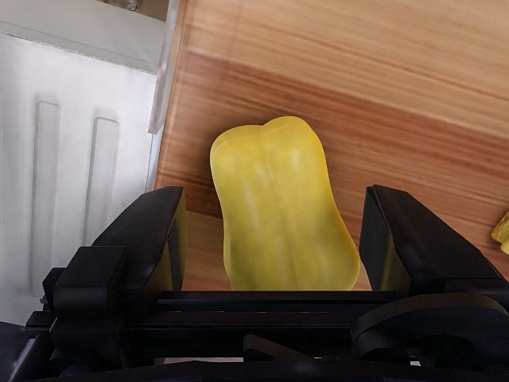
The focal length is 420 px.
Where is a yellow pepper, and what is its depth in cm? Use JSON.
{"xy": [273, 192], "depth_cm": 12.3}
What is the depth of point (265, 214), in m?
0.124
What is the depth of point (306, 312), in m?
0.084
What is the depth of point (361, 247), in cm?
12.6
